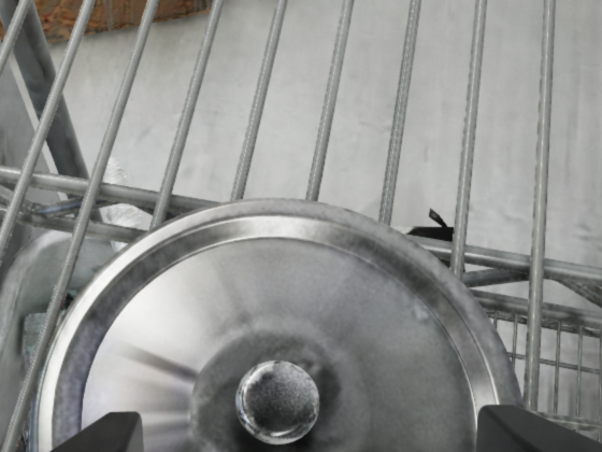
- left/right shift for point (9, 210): 7.1cm to the left
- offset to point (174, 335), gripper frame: 2.2cm to the left / 1.3cm down / 7.1cm forward
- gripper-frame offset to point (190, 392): 1.8cm to the left / 2.2cm down / 6.2cm forward
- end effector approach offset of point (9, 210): 12.8cm
